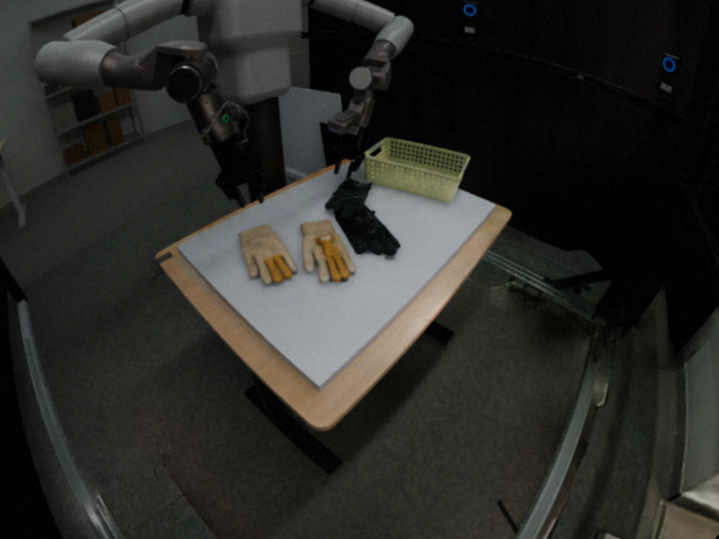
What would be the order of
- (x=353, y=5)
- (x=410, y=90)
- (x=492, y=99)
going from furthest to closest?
(x=410, y=90), (x=492, y=99), (x=353, y=5)

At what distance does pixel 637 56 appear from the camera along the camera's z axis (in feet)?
2.565

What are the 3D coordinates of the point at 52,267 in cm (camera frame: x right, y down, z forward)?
(-195.9, 2.1, 145.6)

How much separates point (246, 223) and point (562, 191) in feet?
4.578

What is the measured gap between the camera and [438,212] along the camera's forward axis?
2.724 ft

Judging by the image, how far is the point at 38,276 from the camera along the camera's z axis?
4.543 ft

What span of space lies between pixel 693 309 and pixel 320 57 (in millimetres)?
2580

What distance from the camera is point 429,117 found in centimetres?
157.4

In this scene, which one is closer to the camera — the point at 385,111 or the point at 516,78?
the point at 516,78

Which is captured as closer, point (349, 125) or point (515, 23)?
point (349, 125)

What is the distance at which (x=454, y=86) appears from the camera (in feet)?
4.544

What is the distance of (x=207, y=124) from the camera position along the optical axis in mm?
449

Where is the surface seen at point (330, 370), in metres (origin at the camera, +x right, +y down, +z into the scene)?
(-0.042, 0.155, 0.486)

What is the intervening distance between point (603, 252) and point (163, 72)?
5.880ft

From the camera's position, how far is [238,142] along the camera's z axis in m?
0.502

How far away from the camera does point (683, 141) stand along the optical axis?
730mm

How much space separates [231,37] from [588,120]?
4.519 feet

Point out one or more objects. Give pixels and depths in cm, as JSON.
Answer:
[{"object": "green plastic basket", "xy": [392, 174], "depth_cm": 88.7}, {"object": "beige glove", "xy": [320, 236], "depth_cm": 71.5}]
